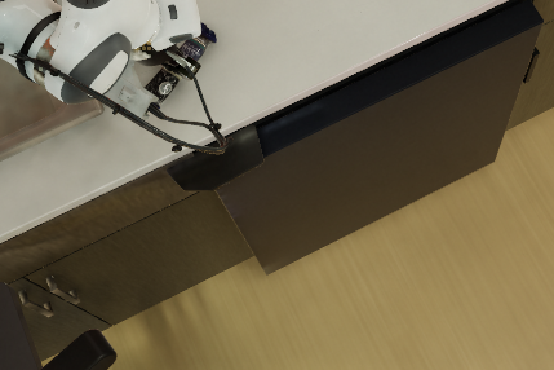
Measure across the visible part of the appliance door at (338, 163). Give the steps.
Physical size ≈ 59.8 cm
Edge pixels: (231, 217), (526, 69)
Apparent size = √((526 - 231)² + (217 - 69)²) = 330 px
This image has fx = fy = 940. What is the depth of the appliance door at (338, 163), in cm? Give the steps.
Distance = focal length × physical size / apparent size = 940 × 59.8 / 330 = 170.3 cm
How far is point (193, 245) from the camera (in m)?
1.86
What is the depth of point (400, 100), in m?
1.54
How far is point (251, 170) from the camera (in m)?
1.46
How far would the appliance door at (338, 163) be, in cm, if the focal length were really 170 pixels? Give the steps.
Distance = focal length × physical size / apparent size = 170 × 59.8 / 330 = 30.8 cm
